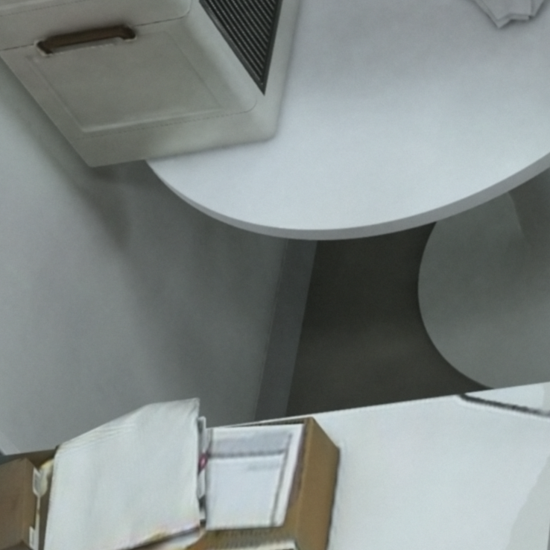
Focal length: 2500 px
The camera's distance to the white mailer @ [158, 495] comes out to 3.01 meters.
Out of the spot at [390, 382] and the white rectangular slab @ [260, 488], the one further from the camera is the spot at [390, 382].
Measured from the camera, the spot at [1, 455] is 3.17 meters away.
